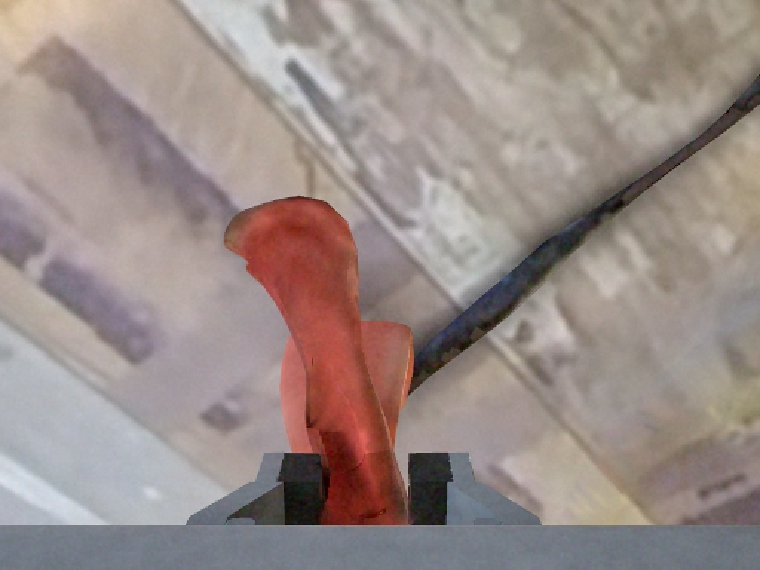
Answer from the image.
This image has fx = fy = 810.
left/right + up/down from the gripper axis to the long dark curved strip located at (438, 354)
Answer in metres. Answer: Go 0.031 metres right and 0.034 metres down.
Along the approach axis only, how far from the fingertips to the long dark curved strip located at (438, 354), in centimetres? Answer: About 18.0 centimetres.
